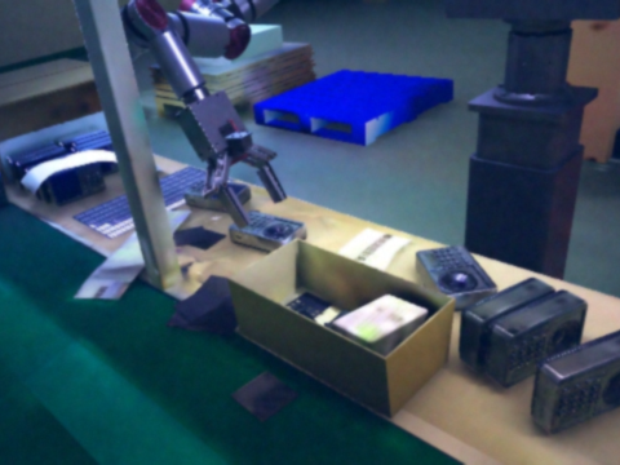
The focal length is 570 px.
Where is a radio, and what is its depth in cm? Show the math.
Position in the image: (512, 362)
Opposite edges: (484, 363), (587, 308)
Apparent size = sqrt((587 - 484)^2 + (363 - 308)^2) = 117 px
Physical size ≈ 12.0 cm
Depth = focal length * physical size / apparent size = 570 * 12.0 / 117 = 58.5 cm
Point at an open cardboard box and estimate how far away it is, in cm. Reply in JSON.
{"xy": [305, 261], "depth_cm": 75.1}
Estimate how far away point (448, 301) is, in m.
0.60
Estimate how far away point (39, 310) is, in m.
0.82
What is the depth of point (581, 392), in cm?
51.1
